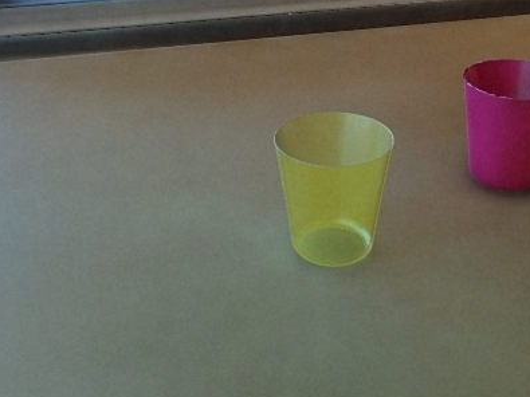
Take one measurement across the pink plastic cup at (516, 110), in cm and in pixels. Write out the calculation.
Actual size ≈ 10.5 cm
Edge pixels: (516, 60), (516, 190)
Size in the image = 190 - 60 = 130 px
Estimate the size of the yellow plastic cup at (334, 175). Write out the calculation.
Actual size ≈ 10.6 cm
Edge pixels: (334, 111), (334, 266)
Size in the image = 266 - 111 = 155 px
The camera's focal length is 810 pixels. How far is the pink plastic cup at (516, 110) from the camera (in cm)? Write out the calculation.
Distance = focal length * actual size / size in the image = 810 * 10.5 / 130 = 65.4 cm
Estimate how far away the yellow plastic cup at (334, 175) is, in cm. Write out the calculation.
Distance = focal length * actual size / size in the image = 810 * 10.6 / 155 = 55.4 cm
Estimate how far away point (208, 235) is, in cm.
57.4
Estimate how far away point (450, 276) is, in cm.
52.9
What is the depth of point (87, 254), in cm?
55.4
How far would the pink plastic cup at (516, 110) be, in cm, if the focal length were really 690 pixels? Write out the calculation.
Distance = focal length * actual size / size in the image = 690 * 10.5 / 130 = 55.7 cm
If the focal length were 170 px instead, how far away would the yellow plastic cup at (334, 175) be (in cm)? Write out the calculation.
Distance = focal length * actual size / size in the image = 170 * 10.6 / 155 = 11.6 cm
